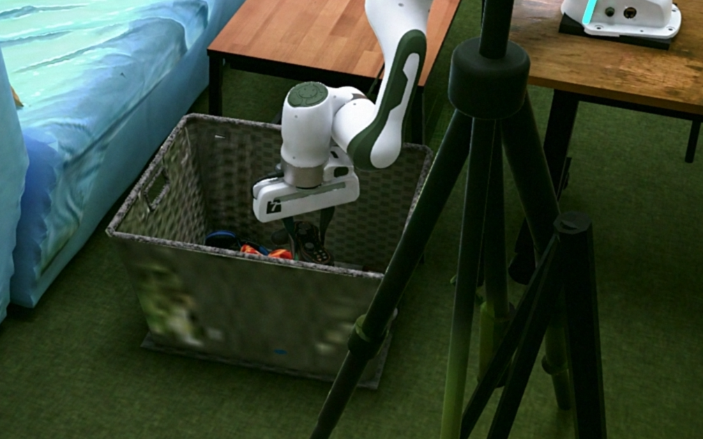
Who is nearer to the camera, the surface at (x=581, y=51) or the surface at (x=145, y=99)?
surface at (x=581, y=51)

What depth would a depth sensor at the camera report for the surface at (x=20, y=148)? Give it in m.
1.62

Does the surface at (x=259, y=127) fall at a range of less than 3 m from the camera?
yes

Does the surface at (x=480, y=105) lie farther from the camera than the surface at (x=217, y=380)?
no

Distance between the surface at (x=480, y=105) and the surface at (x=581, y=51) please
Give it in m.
0.84

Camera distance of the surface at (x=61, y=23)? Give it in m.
1.97

